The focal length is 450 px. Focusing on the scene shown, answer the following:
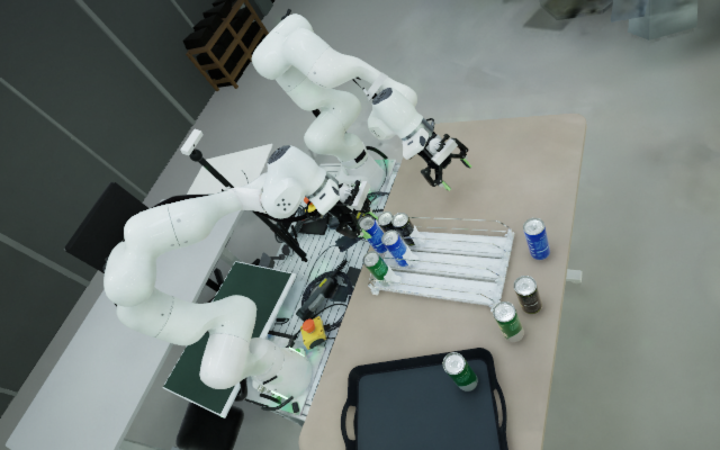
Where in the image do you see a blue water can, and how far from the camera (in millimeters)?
(377, 242), 1322 millimeters

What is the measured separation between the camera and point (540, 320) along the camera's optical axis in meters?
1.14

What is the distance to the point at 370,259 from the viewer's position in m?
1.30

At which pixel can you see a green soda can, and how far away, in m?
(506, 313), 1.051 m

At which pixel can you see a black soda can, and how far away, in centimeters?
[525,295], 107.2 centimeters

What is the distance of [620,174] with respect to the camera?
2283mm

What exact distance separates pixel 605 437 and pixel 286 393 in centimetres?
122.0

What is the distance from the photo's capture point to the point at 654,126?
92.79 inches

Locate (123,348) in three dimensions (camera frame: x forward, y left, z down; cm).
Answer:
(180.7, 94.2, 49.0)

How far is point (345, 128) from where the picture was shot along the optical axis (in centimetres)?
161.1

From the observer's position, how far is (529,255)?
1.25 meters

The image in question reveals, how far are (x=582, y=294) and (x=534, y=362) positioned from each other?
110.9 cm

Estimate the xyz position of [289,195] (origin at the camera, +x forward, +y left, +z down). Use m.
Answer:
(1.122, 0.174, -0.074)

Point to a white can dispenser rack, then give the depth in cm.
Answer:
(441, 269), 133.1 cm

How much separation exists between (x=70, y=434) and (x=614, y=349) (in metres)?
2.13

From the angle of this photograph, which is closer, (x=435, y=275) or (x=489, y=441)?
(x=489, y=441)

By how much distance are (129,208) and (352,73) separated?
5.794 feet

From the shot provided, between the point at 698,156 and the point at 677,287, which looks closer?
the point at 677,287

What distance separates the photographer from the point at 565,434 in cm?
176.4

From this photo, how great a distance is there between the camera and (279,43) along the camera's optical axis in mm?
1336

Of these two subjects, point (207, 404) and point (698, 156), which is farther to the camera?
point (698, 156)
